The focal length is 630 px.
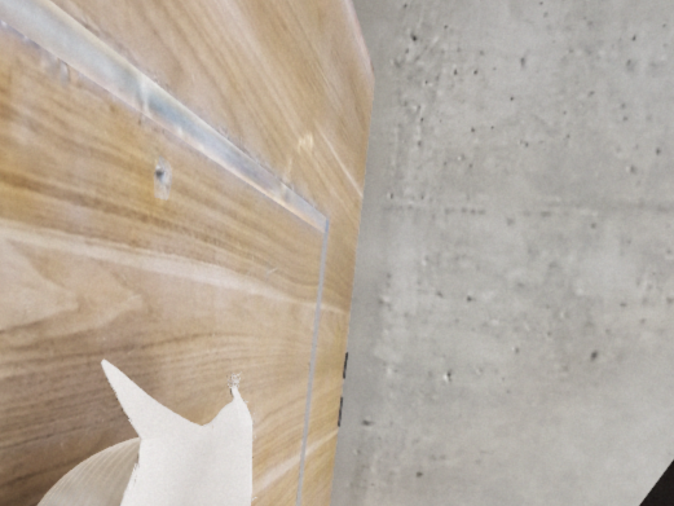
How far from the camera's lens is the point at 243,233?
18.27 inches

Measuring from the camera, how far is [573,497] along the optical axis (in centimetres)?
88.4

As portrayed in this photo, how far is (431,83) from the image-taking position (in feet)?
3.254

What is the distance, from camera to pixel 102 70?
0.269 metres

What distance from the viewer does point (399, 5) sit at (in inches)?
39.98

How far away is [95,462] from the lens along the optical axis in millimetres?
203

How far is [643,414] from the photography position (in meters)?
0.888

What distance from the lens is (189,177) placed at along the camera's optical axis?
1.194 feet

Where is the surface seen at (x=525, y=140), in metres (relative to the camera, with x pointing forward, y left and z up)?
(0.960, -0.228, 0.138)

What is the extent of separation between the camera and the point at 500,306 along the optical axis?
3.062 feet

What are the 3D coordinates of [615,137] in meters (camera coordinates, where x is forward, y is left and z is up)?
(0.943, -0.328, 0.133)
